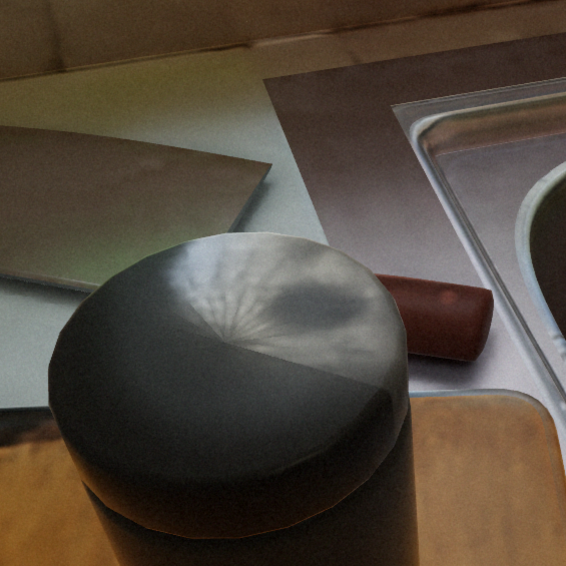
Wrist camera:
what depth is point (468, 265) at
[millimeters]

~387 mm

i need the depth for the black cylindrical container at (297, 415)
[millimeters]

~156 mm

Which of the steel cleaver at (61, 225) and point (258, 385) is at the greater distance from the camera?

the steel cleaver at (61, 225)

